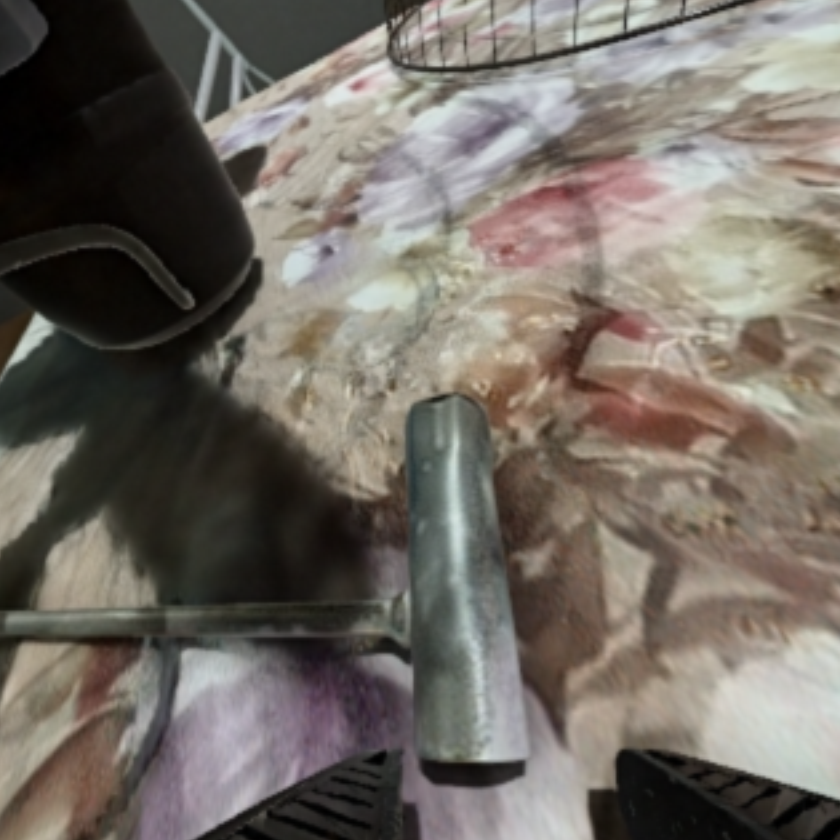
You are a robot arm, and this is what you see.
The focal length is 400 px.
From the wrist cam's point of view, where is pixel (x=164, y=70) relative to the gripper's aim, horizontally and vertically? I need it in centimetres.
11.3 cm to the left and 21.5 cm up, then it's aligned.
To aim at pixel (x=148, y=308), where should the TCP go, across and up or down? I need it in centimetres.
13.1 cm to the left and 12.7 cm up, roughly.
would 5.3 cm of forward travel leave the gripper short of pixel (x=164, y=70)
Yes
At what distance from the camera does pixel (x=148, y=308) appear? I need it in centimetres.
Somewhere near 18.2 cm.
